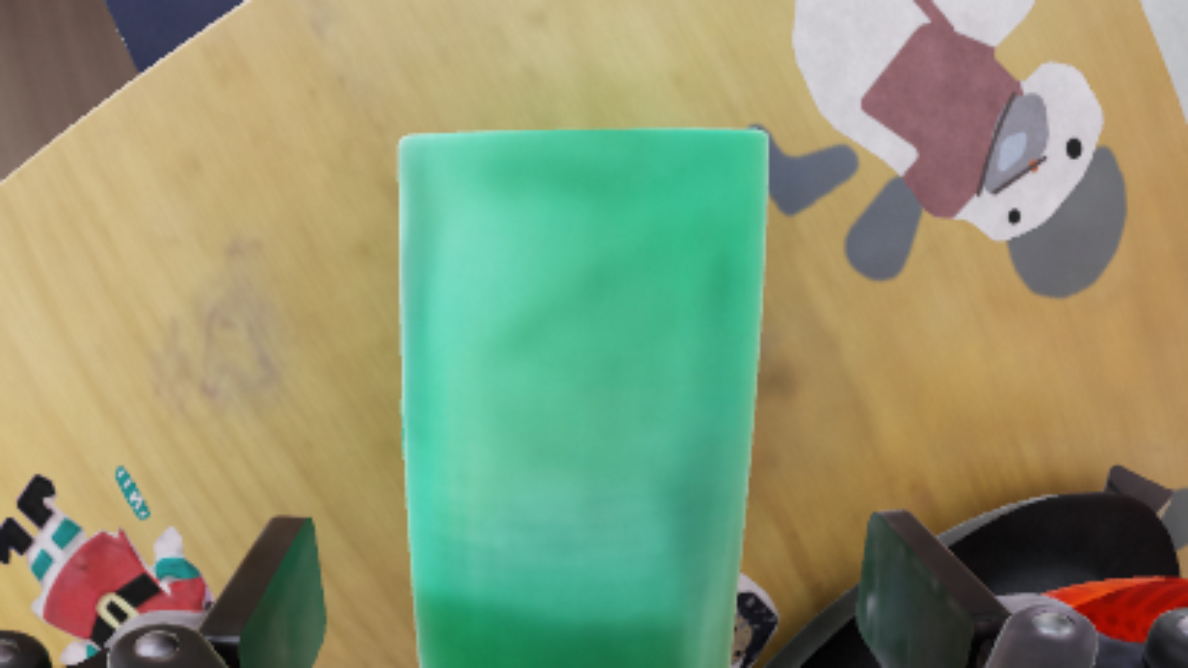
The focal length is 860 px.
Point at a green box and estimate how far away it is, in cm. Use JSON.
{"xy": [634, 342], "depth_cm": 15.8}
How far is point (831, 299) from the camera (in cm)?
24.4
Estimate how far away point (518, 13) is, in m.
0.233
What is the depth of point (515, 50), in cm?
23.4
